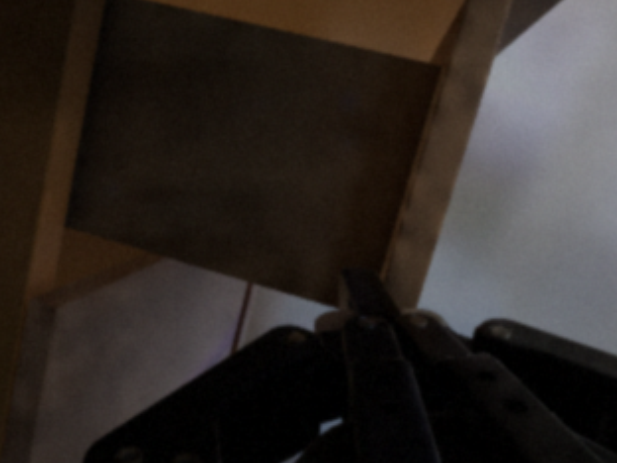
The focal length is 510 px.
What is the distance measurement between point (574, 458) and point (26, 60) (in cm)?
19.8

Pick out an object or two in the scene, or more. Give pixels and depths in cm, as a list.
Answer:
- desk drawer [216,190]: 19.9 cm

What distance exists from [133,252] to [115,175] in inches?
16.28

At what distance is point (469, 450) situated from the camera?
89 mm

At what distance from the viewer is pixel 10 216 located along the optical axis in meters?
0.19

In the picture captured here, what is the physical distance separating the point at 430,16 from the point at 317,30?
11.6 centimetres

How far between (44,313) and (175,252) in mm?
54

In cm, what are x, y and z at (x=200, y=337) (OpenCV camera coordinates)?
(-9.5, 9.1, 43.4)

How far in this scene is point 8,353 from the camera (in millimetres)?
195

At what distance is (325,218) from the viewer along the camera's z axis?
195 mm

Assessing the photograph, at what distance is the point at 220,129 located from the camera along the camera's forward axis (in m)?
0.20

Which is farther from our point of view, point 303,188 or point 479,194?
point 479,194

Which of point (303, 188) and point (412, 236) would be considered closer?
point (412, 236)

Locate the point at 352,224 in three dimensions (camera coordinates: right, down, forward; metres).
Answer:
(0.016, -0.003, 0.194)

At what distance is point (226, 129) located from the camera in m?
0.20

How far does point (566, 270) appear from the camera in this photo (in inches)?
36.54

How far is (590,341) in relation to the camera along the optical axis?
940 mm
